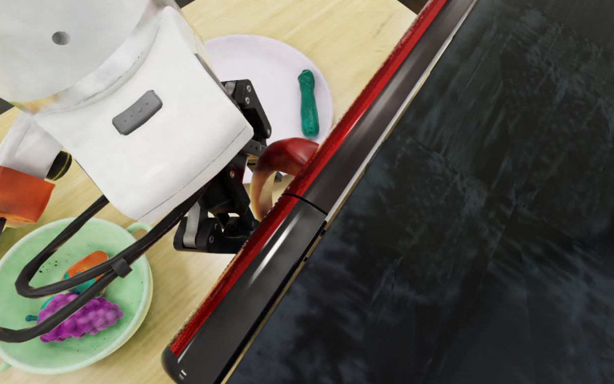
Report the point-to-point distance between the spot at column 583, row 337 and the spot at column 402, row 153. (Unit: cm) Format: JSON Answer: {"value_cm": 12.7}
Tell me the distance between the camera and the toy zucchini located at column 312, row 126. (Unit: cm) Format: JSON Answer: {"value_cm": 52.5}
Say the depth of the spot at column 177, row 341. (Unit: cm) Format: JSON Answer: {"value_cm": 17.0}
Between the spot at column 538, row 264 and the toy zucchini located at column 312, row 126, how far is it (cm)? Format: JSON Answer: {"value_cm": 36.9}
